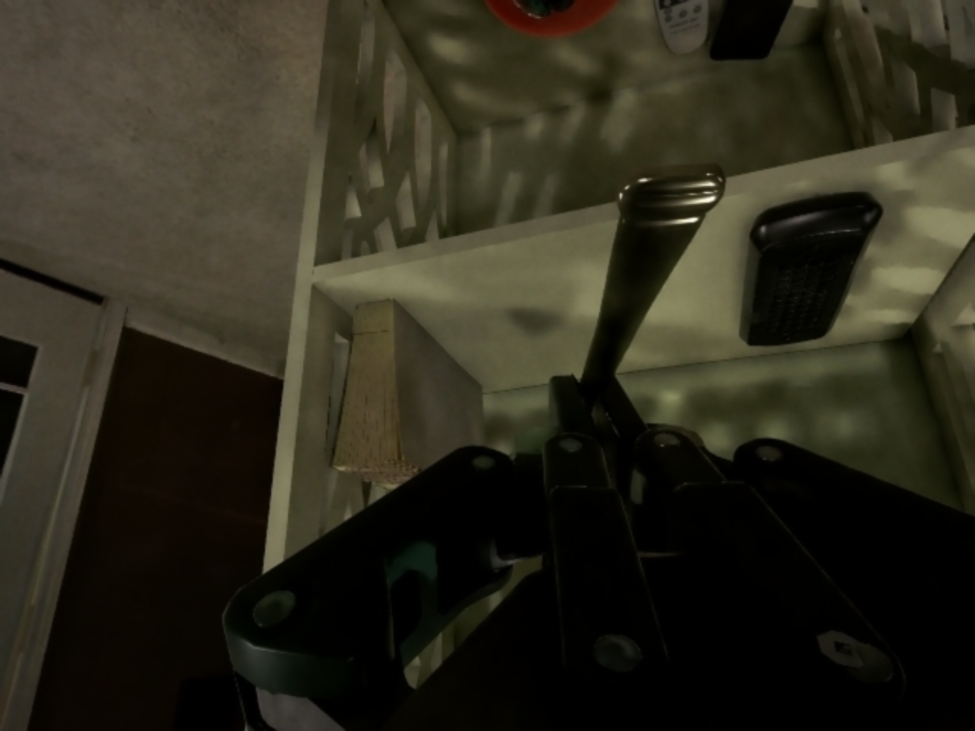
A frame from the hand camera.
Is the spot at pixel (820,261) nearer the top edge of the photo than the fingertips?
Yes.
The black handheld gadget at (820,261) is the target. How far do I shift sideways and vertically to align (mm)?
Translate 150 mm to the right and 9 mm up.
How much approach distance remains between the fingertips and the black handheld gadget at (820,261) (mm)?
About 155 mm.
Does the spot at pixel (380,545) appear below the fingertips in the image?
Yes.
